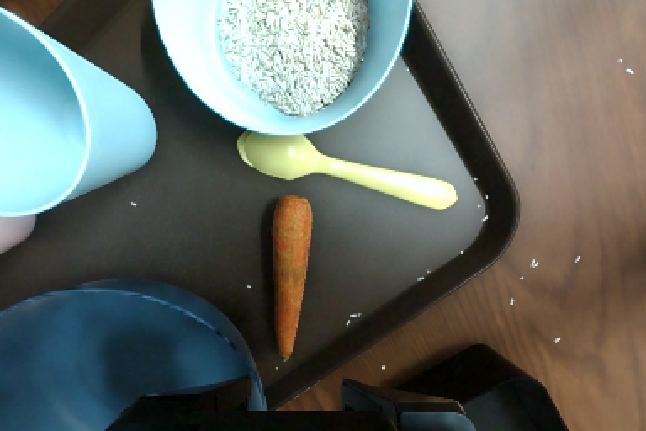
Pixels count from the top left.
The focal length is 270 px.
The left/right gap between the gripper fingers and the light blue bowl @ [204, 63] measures 5.2 cm to the left.
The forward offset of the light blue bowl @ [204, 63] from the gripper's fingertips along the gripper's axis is 0.6 cm.
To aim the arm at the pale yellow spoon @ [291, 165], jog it 0.1 cm to the left and 12.8 cm up.
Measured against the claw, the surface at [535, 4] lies right.
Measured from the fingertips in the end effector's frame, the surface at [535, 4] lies 15.6 cm to the right, 23.0 cm up and 1.8 cm forward.
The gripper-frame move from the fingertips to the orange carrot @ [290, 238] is 0.2 cm to the left, 8.0 cm up and 3.1 cm forward.
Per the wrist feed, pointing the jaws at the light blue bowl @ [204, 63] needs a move up.
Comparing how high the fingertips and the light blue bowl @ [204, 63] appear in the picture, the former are lower.
